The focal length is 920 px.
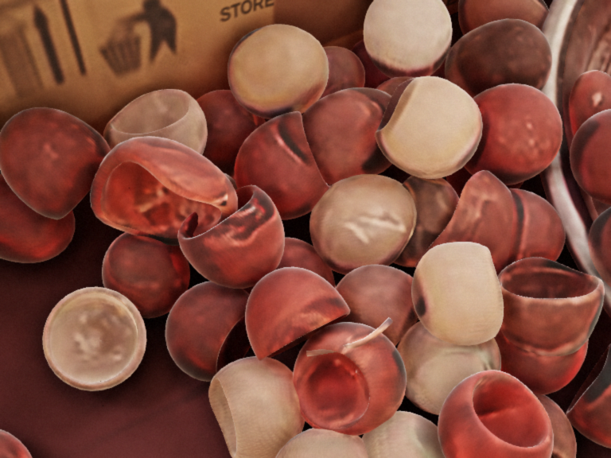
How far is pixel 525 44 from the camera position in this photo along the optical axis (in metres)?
0.307

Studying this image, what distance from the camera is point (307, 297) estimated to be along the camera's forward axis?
10.34 inches

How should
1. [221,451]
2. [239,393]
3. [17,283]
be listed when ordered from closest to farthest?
[239,393]
[221,451]
[17,283]

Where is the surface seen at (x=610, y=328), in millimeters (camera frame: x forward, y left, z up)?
(310, -103, -34)

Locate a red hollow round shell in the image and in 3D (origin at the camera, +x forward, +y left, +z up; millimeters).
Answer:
(342,369), at (275, -11, -42)

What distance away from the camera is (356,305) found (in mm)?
279

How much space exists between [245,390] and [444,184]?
3.72 inches

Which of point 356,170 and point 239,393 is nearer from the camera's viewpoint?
point 239,393

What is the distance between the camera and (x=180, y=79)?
31.2cm

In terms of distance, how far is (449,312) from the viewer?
261mm

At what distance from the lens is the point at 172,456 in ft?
0.932

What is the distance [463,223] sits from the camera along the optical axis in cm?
28.5

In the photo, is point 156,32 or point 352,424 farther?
point 156,32

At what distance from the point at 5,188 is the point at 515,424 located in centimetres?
17.2

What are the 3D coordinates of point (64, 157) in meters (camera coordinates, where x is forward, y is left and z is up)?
(0.272, 0.071, 0.021)

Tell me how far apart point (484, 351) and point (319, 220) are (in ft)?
0.219

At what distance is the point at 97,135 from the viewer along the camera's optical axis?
284 millimetres

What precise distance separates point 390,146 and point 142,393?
0.111 m
